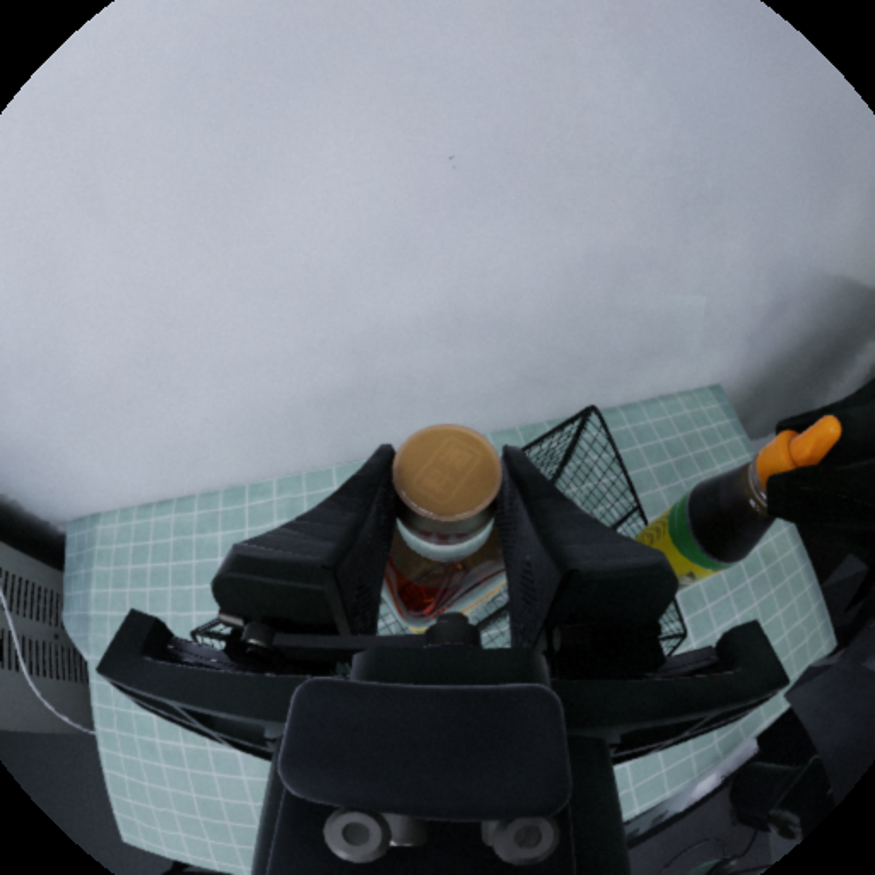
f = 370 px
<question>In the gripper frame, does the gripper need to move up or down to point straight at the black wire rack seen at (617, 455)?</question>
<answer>down</answer>
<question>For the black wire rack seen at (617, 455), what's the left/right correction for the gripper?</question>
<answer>right by 0.142 m</answer>
